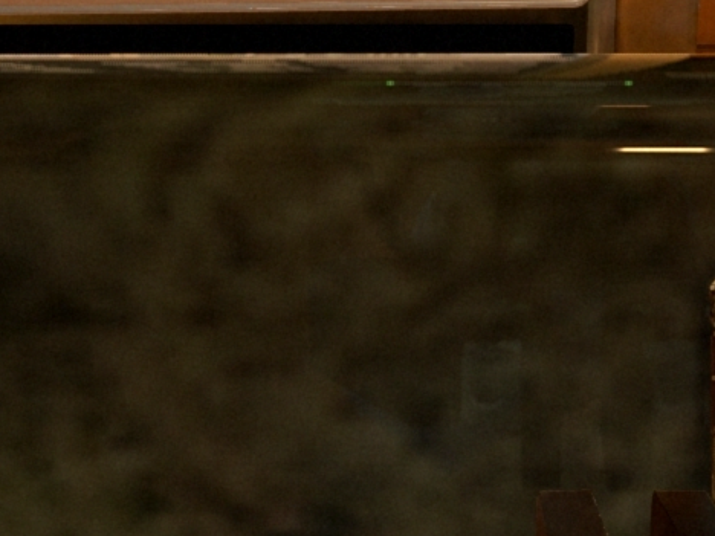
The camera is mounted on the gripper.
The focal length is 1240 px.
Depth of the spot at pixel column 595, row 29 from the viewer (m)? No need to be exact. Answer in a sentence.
Along the camera's viewing axis, the spot at pixel column 595, row 29 is 0.30 m out.
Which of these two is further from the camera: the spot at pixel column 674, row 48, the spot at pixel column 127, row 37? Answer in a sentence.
Seen from the camera, of the spot at pixel column 674, row 48 and the spot at pixel column 127, row 37 the further one is the spot at pixel column 127, row 37.
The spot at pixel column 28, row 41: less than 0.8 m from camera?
yes
